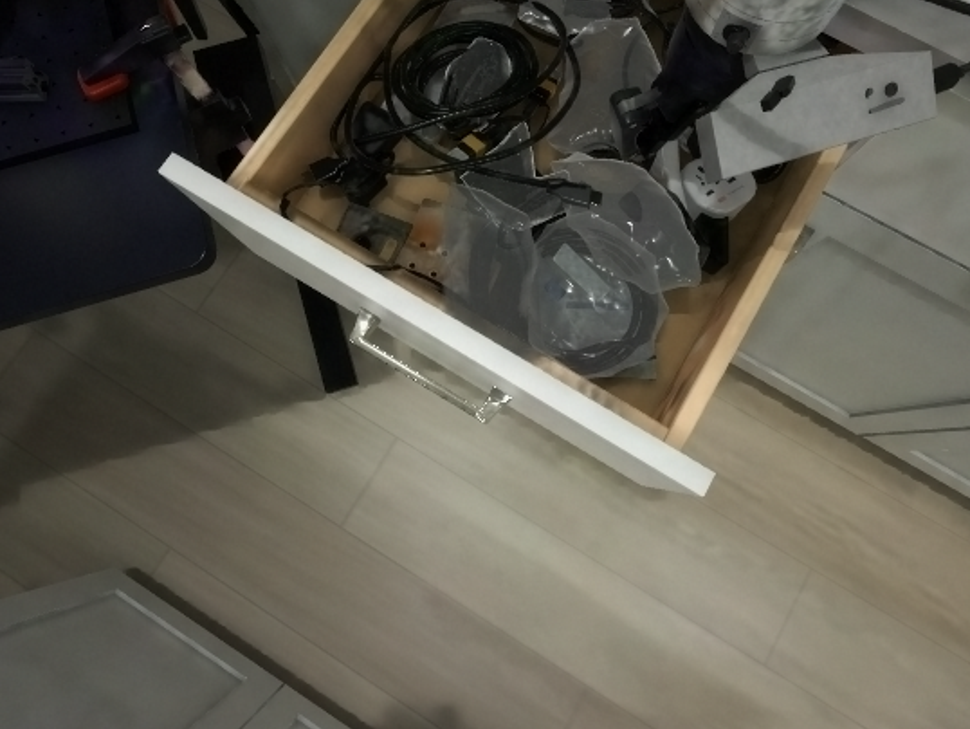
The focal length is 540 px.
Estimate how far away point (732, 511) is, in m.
1.21
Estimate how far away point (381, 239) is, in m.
0.49
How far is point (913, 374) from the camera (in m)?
0.81
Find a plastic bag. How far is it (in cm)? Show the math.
Location: (473, 237)
Opposite edges: (443, 283), (537, 261)
Apparent span = sqrt((537 - 443)^2 + (283 - 261)^2) = 97 px
Actual span ≈ 7.3 cm
Distance from the camera = focal length * actual span / apparent span = 540 * 7.3 / 97 = 40.6 cm
